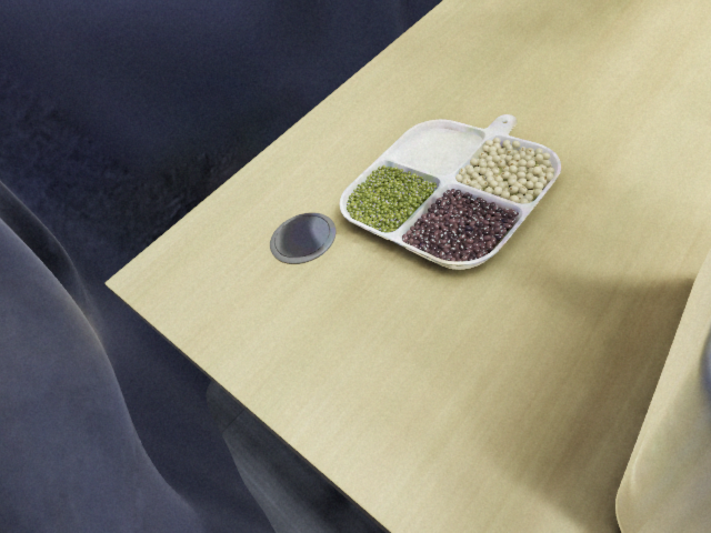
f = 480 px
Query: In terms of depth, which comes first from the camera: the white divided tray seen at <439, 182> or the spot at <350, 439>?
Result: Looks like the spot at <350, 439>.
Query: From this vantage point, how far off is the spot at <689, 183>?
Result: I'd estimate 39.5 centimeters.
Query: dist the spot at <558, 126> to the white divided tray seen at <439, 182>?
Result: My estimate is 14.3 centimeters.
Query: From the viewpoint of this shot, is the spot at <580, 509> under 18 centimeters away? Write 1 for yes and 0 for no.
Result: 0
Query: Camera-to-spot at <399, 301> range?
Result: Estimated at 38.5 centimeters.
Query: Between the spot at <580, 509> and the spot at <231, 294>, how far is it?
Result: ~30.6 centimeters
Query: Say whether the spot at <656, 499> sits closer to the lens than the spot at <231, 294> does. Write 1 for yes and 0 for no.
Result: 1
